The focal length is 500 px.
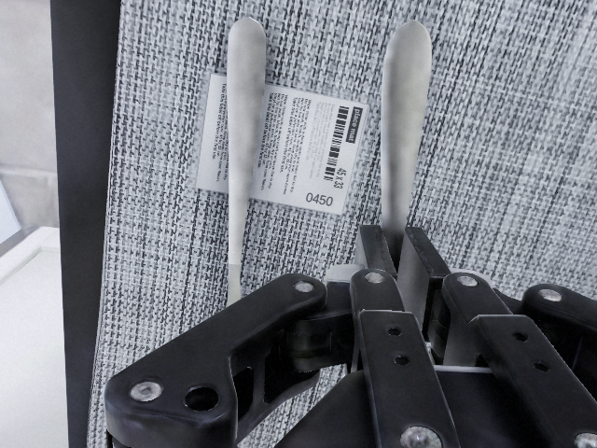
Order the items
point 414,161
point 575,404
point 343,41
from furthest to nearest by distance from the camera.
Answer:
1. point 343,41
2. point 414,161
3. point 575,404

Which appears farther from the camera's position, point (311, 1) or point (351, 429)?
point (311, 1)

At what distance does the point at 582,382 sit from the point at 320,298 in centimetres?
6.7

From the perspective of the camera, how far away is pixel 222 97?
188mm

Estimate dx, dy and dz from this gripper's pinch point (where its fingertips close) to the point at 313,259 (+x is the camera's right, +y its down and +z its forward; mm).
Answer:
(-24, 5, 39)

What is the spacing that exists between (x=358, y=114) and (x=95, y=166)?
0.350 ft

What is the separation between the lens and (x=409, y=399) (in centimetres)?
8.0

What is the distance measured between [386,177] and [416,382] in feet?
0.282

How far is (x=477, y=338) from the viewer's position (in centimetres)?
10.4

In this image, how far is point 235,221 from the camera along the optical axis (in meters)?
0.192

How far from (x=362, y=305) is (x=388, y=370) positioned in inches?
1.09

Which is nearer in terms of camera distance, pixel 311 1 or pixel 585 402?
pixel 585 402

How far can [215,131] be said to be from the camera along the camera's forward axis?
19.3cm

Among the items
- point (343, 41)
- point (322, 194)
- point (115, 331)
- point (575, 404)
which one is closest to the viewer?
point (575, 404)

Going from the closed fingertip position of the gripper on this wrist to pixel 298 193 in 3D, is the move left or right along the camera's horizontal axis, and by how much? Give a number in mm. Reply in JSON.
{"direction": "left", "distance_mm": 30}

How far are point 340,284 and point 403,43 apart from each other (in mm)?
73

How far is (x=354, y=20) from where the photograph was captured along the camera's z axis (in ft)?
0.587

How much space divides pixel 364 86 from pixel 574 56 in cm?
7.6

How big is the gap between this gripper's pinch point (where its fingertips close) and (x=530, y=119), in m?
0.078

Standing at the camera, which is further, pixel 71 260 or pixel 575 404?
pixel 71 260

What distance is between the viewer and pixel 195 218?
20.6cm

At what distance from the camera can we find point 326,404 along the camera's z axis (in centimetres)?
8.8

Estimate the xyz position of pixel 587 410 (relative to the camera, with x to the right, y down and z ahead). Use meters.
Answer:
(0.046, 0.030, 0.080)

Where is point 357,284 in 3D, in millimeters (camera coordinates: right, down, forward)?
(15, 15, 123)

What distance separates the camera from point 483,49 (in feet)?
0.598

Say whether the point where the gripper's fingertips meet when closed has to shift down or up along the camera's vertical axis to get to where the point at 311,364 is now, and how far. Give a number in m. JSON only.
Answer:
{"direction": "down", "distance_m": 0.024}

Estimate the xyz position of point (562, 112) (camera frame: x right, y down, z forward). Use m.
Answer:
(0.100, -0.042, 0.191)
